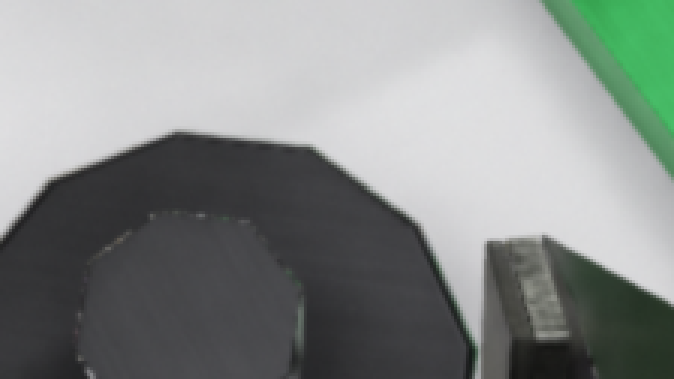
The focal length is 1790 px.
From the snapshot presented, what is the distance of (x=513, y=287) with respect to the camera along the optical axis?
0.151 meters

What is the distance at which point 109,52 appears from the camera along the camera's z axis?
9.31 inches

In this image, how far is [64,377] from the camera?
0.631ft

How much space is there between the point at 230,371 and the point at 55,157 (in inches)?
3.05

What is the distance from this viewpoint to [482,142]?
0.234 m

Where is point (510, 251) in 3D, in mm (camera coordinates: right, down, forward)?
(15, 5, 159)

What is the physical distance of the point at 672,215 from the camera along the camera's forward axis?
23.1cm

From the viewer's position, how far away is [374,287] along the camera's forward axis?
7.72 inches

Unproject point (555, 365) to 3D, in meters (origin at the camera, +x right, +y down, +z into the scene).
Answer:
(0.017, 0.014, 0.143)

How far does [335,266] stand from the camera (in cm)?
19.7

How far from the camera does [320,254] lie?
7.76 inches

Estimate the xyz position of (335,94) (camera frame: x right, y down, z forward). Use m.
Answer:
(0.000, -0.012, 0.235)

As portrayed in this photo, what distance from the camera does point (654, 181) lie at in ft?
0.762
